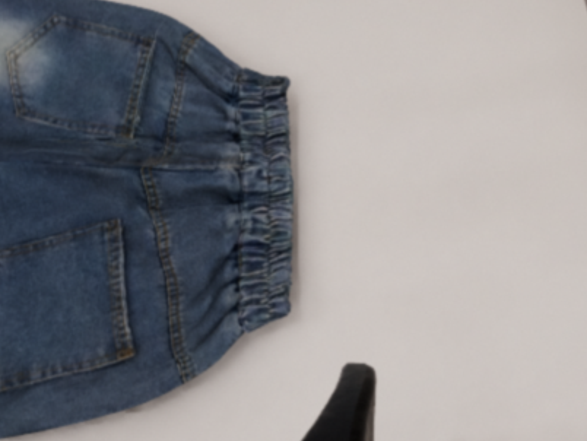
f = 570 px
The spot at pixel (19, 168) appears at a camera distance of fifty-two centimetres.
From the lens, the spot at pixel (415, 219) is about forty-six centimetres away.
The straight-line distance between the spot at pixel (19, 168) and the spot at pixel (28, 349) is fifteen centimetres.
